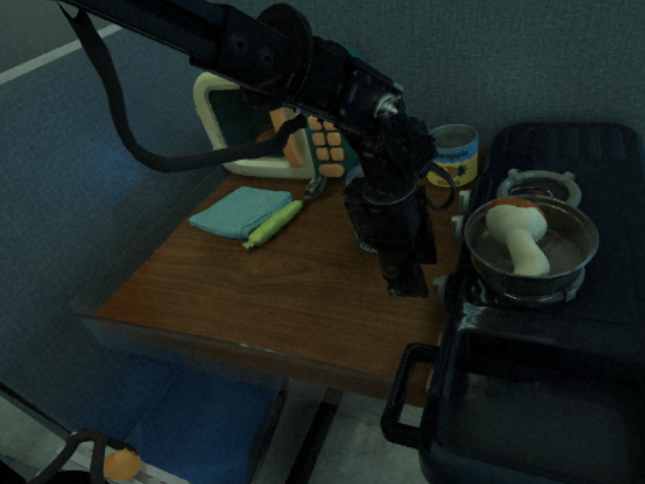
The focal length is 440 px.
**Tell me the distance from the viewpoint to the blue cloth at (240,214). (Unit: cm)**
59.7 centimetres

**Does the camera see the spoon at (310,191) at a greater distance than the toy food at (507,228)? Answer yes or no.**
Yes

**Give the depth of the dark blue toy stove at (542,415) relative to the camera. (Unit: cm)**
29.5 centimetres

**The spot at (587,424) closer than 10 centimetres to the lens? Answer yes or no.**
No

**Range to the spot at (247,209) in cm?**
60.5 centimetres

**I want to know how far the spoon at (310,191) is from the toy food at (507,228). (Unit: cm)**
31.9 centimetres

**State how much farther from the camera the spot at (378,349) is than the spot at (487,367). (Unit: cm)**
5.5 centimetres

